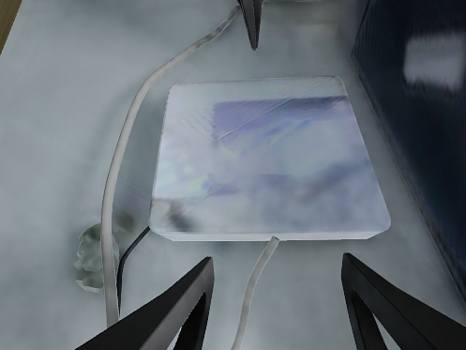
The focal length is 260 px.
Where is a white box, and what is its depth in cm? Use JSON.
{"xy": [222, 161], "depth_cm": 16.6}
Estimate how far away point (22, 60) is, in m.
0.254
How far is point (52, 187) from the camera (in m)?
0.196
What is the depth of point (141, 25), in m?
0.280
